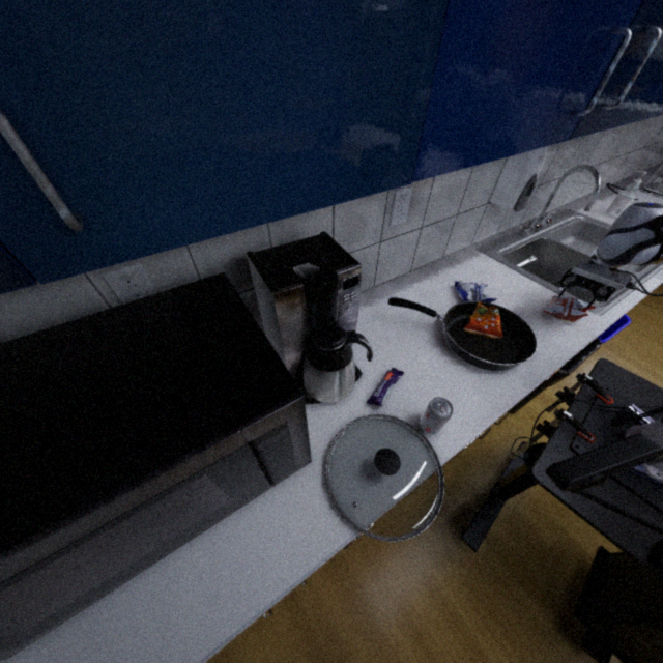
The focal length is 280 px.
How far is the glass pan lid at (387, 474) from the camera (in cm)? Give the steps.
Real span ~ 27.5 cm
Edges: (344, 518), (425, 437)
Span in pixels = sqrt((425 - 344)**2 + (518 - 437)**2) = 115 px
Distance from the camera = focal length * real span / span in pixels = 280 * 27.5 / 115 = 67.0 cm
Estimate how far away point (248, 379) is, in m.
0.46
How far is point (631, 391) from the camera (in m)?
0.93
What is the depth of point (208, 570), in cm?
55.1
